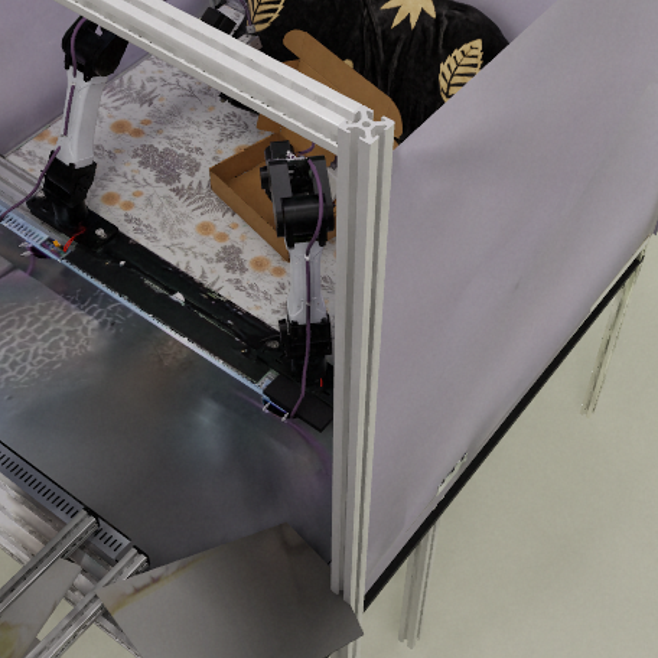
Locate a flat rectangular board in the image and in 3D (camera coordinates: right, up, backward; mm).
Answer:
(209, 655), at (-179, -494, -1779)

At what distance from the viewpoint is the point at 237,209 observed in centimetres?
235.4

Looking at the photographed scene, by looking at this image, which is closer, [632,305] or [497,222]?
[497,222]

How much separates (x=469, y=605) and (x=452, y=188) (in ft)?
5.141

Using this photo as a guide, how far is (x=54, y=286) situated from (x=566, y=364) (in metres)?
1.449

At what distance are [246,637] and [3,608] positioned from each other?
0.373 metres

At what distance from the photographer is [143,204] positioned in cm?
238.6

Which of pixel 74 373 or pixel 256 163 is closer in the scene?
pixel 74 373

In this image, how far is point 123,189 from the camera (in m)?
2.411

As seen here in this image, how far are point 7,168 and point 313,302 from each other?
87.5cm

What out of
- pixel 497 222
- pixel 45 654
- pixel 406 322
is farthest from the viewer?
pixel 45 654

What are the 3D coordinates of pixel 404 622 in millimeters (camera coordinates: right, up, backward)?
(165, -636, -2522)

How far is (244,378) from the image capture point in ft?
6.933

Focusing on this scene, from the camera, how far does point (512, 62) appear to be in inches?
50.44

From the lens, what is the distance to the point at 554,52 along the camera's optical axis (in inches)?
54.19

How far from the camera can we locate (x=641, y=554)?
8.981 feet

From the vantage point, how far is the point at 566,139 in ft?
5.219

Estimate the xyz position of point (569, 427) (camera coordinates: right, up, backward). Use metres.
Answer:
(0.621, -0.256, -2.957)
